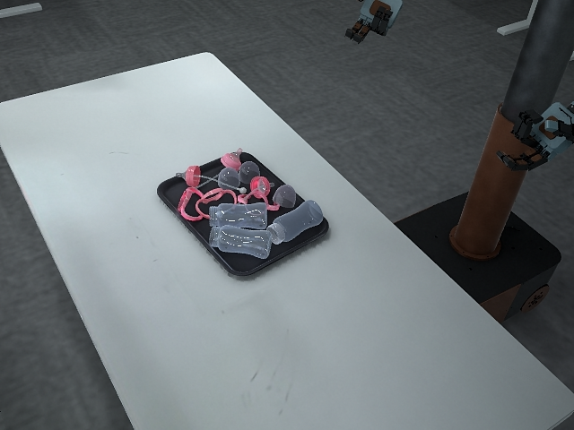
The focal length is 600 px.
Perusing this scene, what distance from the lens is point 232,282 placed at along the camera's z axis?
141.2 cm

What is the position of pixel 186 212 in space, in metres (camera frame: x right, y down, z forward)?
(-0.263, -0.006, 1.575)

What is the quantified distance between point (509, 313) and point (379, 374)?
1.198 metres

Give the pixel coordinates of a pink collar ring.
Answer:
[195,175]

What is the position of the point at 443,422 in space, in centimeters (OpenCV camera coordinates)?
(30.8, 40.9, 117.8)

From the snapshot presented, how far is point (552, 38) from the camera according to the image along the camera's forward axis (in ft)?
5.365

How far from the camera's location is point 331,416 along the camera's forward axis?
117.6 cm

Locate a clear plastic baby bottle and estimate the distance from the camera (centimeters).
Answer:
(307,212), 150.8 centimeters

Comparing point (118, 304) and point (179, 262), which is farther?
point (179, 262)

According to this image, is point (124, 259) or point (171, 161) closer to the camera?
point (124, 259)

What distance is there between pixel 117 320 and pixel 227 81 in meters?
1.041

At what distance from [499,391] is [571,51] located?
999 millimetres

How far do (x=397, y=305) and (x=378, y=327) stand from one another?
8.3 centimetres

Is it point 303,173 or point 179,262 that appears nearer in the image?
point 179,262

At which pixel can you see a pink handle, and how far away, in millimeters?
(186, 193), 1546 millimeters

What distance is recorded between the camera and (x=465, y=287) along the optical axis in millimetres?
2105

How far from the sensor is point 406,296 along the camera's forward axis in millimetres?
1406

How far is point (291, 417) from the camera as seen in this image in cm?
117.0

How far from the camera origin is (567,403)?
4.008 ft

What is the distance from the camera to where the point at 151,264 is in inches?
56.71
